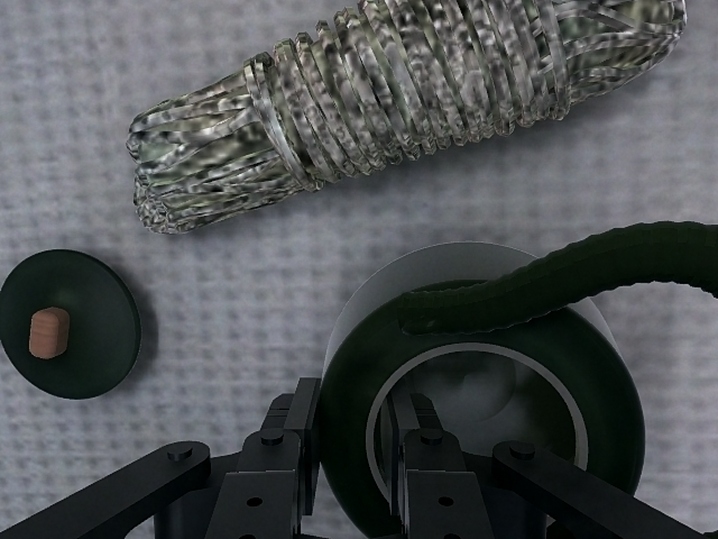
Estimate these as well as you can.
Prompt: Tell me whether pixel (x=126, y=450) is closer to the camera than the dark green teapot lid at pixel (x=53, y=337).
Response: no

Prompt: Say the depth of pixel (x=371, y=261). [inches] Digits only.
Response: 7.6

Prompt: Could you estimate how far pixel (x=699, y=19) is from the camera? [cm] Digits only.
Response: 16.6

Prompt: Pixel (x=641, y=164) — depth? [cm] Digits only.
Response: 17.6

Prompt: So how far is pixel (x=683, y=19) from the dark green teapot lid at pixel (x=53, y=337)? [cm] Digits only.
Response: 23.0

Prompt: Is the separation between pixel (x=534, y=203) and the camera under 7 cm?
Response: no

